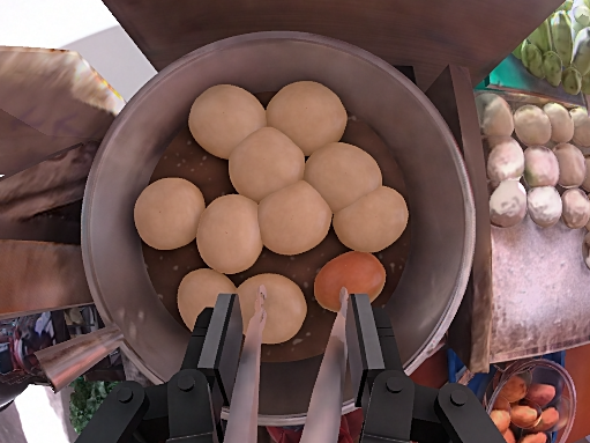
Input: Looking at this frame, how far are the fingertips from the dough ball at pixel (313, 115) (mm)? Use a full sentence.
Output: The dough ball at pixel (313, 115) lies roughly 250 mm from the fingertips.
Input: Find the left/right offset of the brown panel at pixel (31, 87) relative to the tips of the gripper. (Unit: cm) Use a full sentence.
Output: The sideways correction needed to align the end effector with the brown panel at pixel (31, 87) is 22.2 cm left.
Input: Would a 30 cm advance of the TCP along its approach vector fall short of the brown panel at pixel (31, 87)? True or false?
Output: false
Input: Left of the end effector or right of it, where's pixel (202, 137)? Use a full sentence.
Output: Pixel (202, 137) is positioned to the gripper's left.
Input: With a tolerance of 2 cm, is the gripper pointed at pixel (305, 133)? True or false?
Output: true
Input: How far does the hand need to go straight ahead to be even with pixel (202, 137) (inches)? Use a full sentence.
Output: Looking down the gripper's axis, the fingertips are behind pixel (202, 137) by 9.7 in.
